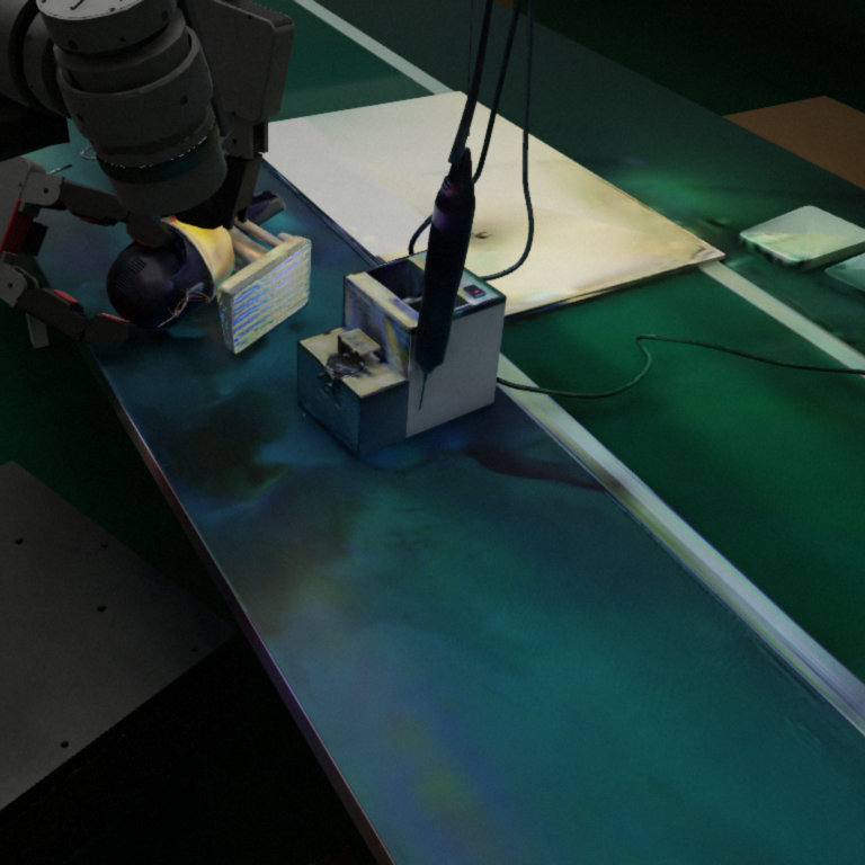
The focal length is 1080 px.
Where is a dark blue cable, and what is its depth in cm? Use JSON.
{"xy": [531, 19], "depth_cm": 118.8}
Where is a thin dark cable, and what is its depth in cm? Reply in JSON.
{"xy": [843, 371], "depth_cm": 131.5}
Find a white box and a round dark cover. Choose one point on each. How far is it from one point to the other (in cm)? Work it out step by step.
White box: pixel (813, 230), depth ~ 162.2 cm
Round dark cover: pixel (133, 301), depth ~ 127.4 cm
Difference in the image plane ~ 95.3 cm
Depth difference = 162.2 - 127.4 = 34.8 cm
Straight-line distance = sqrt(difference in the image plane**2 + depth difference**2) = sqrt(95.3**2 + 34.8**2) = 101.5 cm
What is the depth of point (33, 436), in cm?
236.9
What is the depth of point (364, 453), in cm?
117.3
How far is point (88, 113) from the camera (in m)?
0.697
